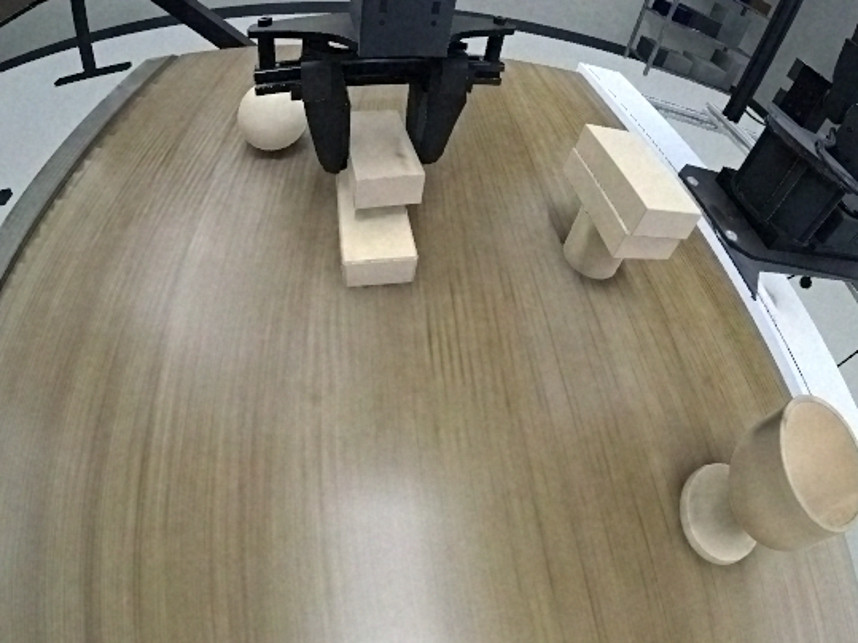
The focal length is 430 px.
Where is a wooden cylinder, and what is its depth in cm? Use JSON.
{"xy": [583, 236], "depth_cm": 19.1}
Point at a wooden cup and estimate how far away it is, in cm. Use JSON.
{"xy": [764, 500], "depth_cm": 9.8}
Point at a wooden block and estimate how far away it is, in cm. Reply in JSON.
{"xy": [382, 183], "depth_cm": 16.0}
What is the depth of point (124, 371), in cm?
12.3
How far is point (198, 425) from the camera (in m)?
0.121
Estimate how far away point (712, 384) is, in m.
0.181
